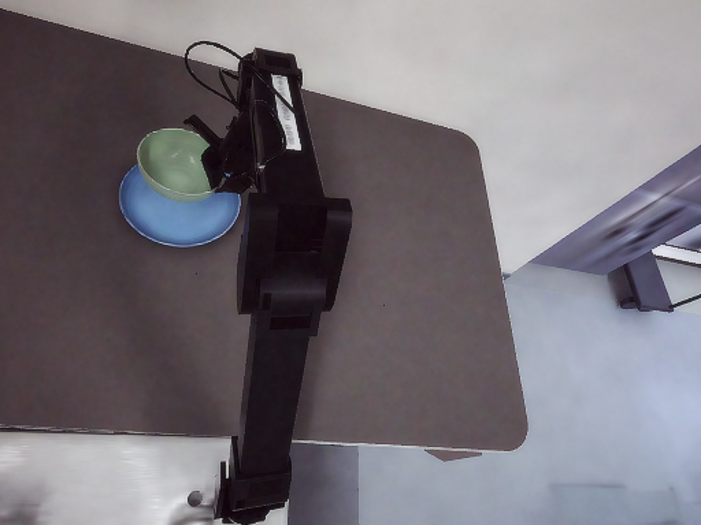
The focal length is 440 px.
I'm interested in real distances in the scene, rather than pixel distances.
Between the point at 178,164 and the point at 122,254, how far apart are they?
6.91 inches

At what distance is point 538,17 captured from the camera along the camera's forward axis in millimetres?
876

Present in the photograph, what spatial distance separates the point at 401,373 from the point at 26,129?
2.560 ft

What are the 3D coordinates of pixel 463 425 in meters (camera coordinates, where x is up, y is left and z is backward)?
(-0.288, -0.199, -0.771)

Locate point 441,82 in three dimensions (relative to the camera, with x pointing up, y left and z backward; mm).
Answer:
(417, -211, -1015)

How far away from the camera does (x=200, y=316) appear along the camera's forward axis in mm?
709

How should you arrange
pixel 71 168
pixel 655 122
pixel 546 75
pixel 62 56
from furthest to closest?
1. pixel 655 122
2. pixel 546 75
3. pixel 62 56
4. pixel 71 168

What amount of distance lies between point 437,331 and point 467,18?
62.8 cm

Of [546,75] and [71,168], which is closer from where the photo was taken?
[71,168]

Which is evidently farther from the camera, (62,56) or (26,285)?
(62,56)

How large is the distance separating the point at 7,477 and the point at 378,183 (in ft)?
2.560

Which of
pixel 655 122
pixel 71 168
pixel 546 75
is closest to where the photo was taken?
pixel 71 168

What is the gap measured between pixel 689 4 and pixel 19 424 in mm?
1336

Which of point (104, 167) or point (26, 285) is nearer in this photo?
point (26, 285)

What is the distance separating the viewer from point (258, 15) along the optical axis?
87.3 cm

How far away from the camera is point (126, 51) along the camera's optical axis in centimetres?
90.6

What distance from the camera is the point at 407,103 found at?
106.8 centimetres

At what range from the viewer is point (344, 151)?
0.977 meters

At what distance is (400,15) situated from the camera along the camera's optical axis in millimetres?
873

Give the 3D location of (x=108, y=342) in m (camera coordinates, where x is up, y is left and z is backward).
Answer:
(-0.119, 0.358, -0.649)

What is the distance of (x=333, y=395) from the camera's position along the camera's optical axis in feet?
2.364

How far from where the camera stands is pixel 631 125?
113.3cm

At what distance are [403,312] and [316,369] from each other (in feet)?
0.677
